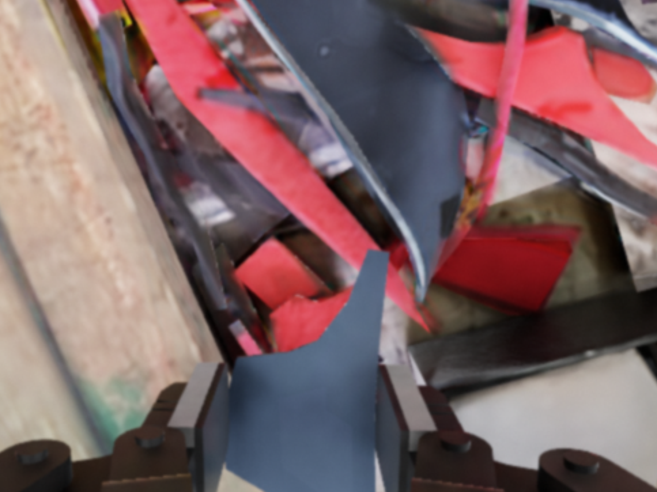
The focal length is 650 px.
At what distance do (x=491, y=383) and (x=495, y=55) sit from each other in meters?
0.09

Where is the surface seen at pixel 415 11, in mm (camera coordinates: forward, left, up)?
(182, -24, 64)

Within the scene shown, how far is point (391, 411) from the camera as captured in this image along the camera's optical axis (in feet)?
0.42

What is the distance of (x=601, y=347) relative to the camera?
19.0 cm

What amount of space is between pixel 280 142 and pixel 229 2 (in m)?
0.04

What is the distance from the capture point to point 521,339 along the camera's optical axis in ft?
0.68

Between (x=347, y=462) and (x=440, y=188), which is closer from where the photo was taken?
(x=347, y=462)

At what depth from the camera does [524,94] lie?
0.18 meters

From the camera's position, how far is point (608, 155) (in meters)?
0.20

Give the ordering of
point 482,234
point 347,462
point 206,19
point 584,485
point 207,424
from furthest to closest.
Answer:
point 482,234 → point 206,19 → point 347,462 → point 207,424 → point 584,485

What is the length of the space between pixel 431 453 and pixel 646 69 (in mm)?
138

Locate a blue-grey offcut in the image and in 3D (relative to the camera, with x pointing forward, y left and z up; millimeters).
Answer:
(321, 404), at (154, 2, -38)

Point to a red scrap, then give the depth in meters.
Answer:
[508, 279], 0.213 meters

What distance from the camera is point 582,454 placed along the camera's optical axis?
4.13 inches

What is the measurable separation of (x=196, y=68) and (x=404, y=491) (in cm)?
11.8

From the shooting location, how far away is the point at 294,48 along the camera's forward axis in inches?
6.74

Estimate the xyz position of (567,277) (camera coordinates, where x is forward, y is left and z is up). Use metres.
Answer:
(0.220, -0.078, -0.011)

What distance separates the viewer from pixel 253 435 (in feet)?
0.51

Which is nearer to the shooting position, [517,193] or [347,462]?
[347,462]
